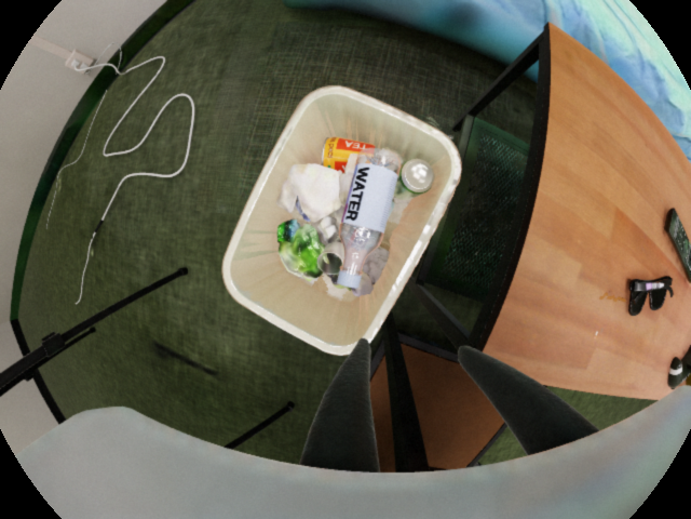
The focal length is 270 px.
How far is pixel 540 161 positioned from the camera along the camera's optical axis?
20.7cm

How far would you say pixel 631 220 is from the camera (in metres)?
0.194

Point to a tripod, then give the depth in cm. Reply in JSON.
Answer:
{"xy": [56, 341], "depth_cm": 28.7}

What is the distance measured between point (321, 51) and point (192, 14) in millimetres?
689

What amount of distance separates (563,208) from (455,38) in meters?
0.579

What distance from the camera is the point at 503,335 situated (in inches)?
8.95

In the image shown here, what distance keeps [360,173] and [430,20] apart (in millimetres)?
511

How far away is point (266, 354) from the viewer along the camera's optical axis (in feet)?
2.474

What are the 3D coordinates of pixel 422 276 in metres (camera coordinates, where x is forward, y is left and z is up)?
(0.555, -0.167, -0.036)

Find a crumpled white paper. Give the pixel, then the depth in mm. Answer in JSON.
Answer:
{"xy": [303, 182], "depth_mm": 356}

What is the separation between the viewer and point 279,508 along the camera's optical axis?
2.8 centimetres

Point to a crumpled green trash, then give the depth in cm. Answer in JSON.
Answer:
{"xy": [308, 249], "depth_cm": 41.4}

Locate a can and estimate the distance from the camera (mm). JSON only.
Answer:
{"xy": [410, 181], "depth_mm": 361}

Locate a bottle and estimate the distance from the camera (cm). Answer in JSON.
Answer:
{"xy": [358, 233], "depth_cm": 34.9}

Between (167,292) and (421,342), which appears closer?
(421,342)

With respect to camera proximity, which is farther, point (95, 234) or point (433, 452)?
point (95, 234)

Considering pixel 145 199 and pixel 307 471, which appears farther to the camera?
pixel 145 199

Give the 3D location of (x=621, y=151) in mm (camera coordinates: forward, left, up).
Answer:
(185, -352, 137)

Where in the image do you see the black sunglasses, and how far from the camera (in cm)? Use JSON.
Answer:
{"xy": [635, 307], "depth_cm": 20.0}

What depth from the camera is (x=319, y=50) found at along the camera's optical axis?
62.9cm

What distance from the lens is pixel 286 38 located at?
63.0cm

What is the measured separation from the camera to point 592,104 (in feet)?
0.599

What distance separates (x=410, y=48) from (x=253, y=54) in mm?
499
